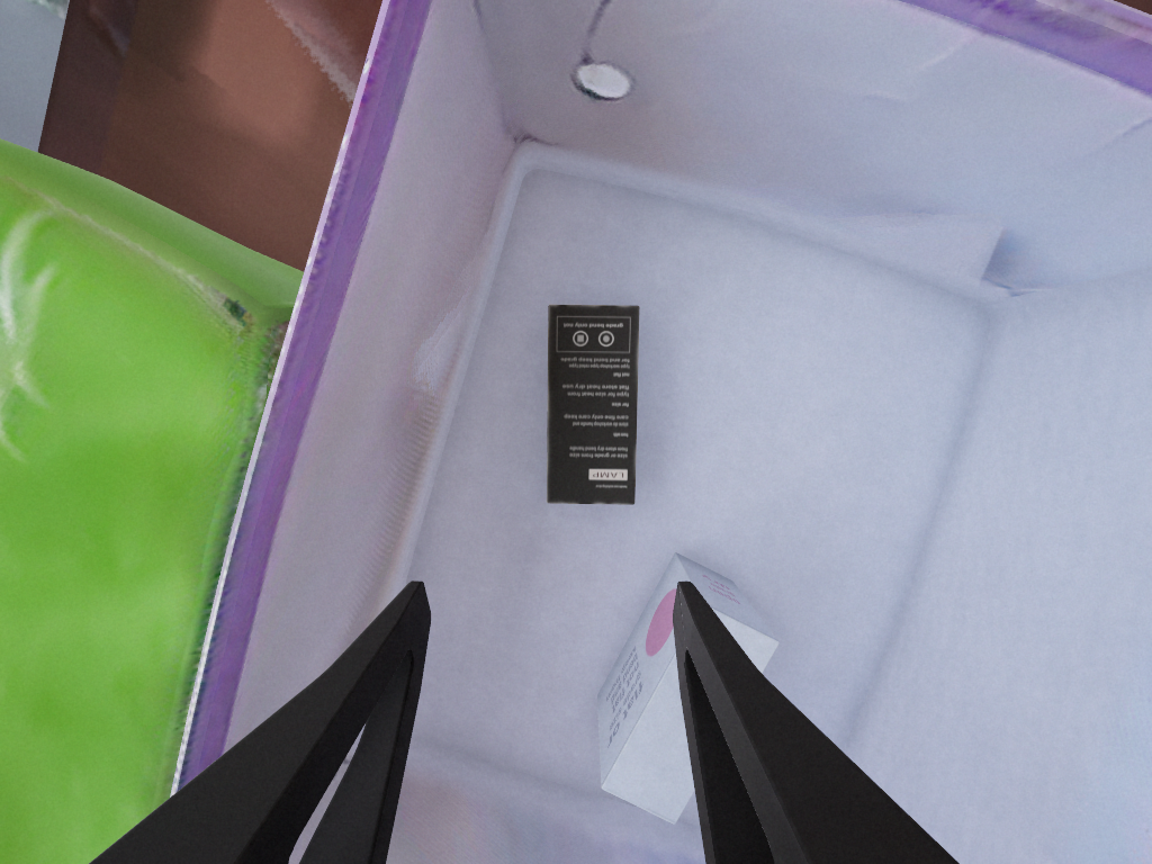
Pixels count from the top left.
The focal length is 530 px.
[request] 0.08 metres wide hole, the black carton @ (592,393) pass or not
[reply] yes
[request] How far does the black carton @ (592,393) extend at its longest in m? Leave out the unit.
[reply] 0.082
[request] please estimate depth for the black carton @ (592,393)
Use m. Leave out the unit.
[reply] 0.219
